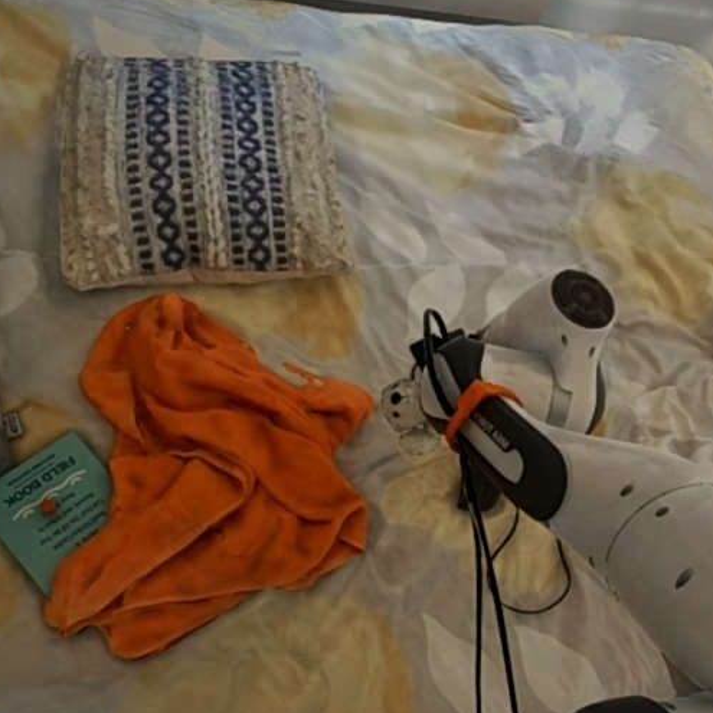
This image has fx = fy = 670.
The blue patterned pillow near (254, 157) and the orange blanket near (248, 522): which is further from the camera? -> the blue patterned pillow
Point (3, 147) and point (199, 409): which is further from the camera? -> point (3, 147)
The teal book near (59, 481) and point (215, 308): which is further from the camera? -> point (215, 308)
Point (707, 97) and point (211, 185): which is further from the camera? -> point (707, 97)
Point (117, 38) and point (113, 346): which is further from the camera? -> point (117, 38)
